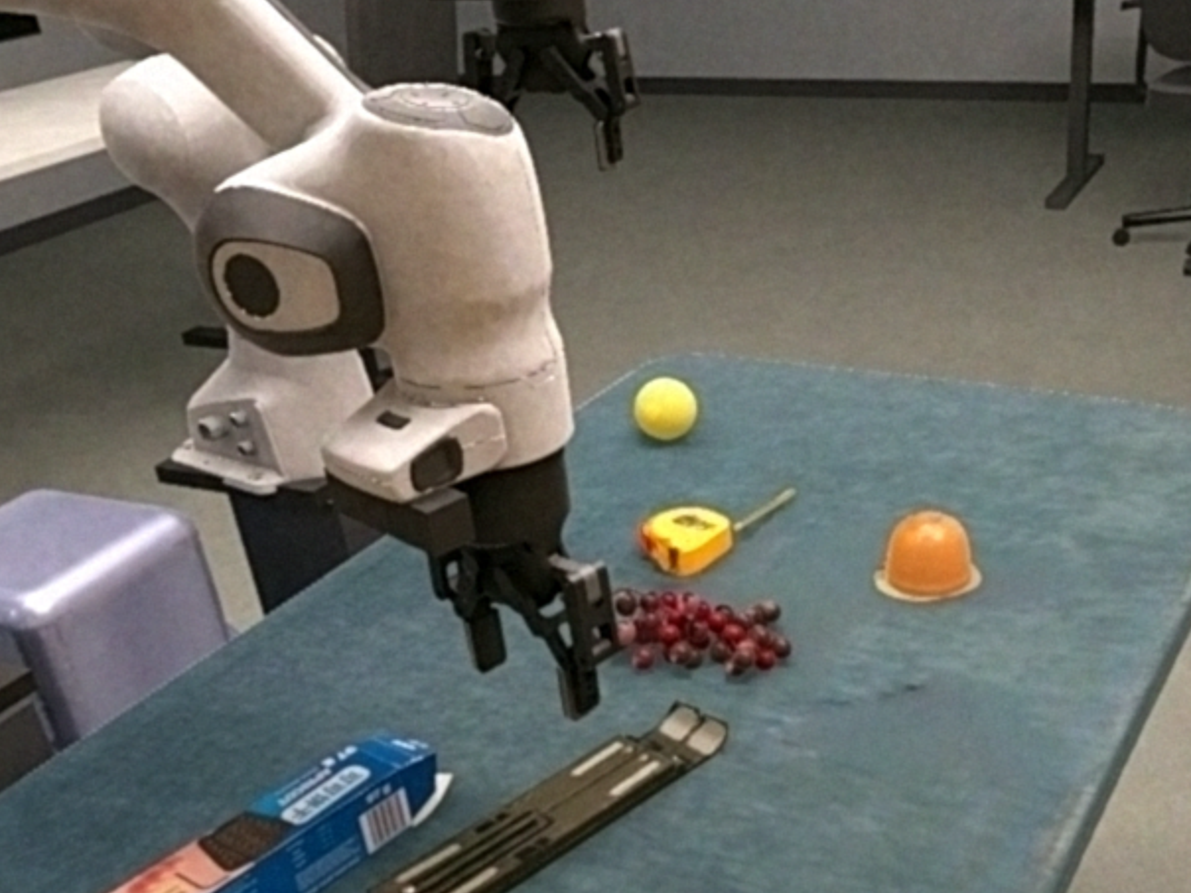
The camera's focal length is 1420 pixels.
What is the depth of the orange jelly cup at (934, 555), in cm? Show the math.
Physical span ≈ 8.6 cm
Opposite edges: (873, 576), (968, 544)
Apparent span = √((968 − 873)² + (576 − 544)²) = 100 px
Depth = focal length × physical span / apparent span = 1420 × 8.6 / 100 = 122.1 cm
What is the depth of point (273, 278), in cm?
69.3
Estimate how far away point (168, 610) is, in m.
1.295
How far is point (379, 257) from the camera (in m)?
0.688
